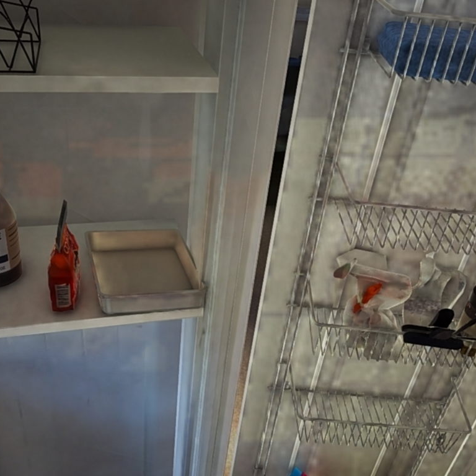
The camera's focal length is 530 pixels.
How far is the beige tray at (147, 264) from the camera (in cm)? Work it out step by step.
Actual size ≈ 17.5 cm
Edges: (93, 273), (195, 266)
Apparent size = √((195 − 93)² + (273 − 266)²) = 102 px
Distance from the camera = focal length × actual size / apparent size = 530 × 17.5 / 102 = 90.9 cm
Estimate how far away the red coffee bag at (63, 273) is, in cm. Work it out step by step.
Actual size ≈ 15.9 cm
Edges: (60, 212), (65, 311)
Apparent size = √((65 − 60)² + (311 − 212)²) = 99 px
Distance from the camera = focal length × actual size / apparent size = 530 × 15.9 / 99 = 85.1 cm
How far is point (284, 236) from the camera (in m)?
0.778
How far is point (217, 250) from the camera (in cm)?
83.4
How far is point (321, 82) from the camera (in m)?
0.654
